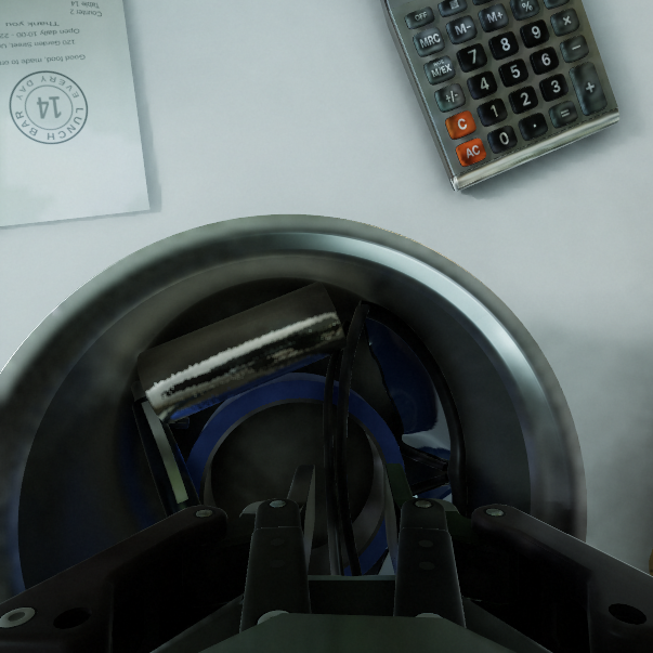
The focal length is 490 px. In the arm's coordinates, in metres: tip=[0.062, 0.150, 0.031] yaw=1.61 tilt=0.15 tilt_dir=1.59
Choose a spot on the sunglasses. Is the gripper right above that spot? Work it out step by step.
Sunglasses: at (408, 371)
Where the gripper would land: (346, 485)
Error right in the picture ≈ 0.035 m
Error up in the picture ≈ 0.039 m
Picture right, in the arm's axes = (cos(yaw), sin(yaw)) = (cos(1.61), sin(1.61)) = (-0.039, 0.999)
Picture up, in the arm's axes = (-sin(yaw), cos(yaw)) = (-0.999, -0.039)
Move = error right × picture right + error up × picture up = 0.035 × (-0.039, 0.999) + 0.039 × (-0.999, -0.039) = (-0.040, 0.033) m
Goal = tip + move = (0.062, 0.150) + (-0.040, 0.033) = (0.022, 0.183) m
Distance to move = √((-0.040)² + 0.033²) = 0.052 m
Lined up (within 0.02 m)? 0.052 ≥ 0.02, so no
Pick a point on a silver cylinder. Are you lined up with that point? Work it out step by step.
Silver cylinder: at (198, 386)
Where the gripper would land: (346, 485)
Error right in the picture ≈ -0.057 m
Error up in the picture ≈ 0.037 m
Picture right, in the arm's axes = (cos(yaw), sin(yaw)) = (cos(1.61), sin(1.61)) = (-0.039, 0.999)
Picture up, in the arm's axes = (-sin(yaw), cos(yaw)) = (-0.999, -0.039)
Move = error right × picture right + error up × picture up = -0.057 × (-0.039, 0.999) + 0.037 × (-0.999, -0.039) = (-0.035, -0.058) m
Goal = tip + move = (0.062, 0.150) + (-0.035, -0.058) = (0.027, 0.092) m
Distance to move = √((-0.035)² + (-0.058)²) = 0.068 m
Lined up (within 0.02 m)? 0.068 ≥ 0.02, so no
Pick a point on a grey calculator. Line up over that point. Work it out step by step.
Grey calculator: at (471, 63)
Where the gripper would land: (346, 485)
Error right in the picture ≈ 0.069 m
Error up in the picture ≈ 0.186 m
Picture right, in the arm's axes = (cos(yaw), sin(yaw)) = (cos(1.61), sin(1.61)) = (-0.039, 0.999)
Picture up, in the arm's axes = (-sin(yaw), cos(yaw)) = (-0.999, -0.039)
Move = error right × picture right + error up × picture up = 0.069 × (-0.039, 0.999) + 0.186 × (-0.999, -0.039) = (-0.189, 0.062) m
Goal = tip + move = (0.062, 0.150) + (-0.189, 0.062) = (-0.127, 0.212) m
Distance to move = √((-0.189)² + 0.062²) = 0.199 m
Lined up to begin with (within 0.02 m)? 0.199 ≥ 0.02, so no
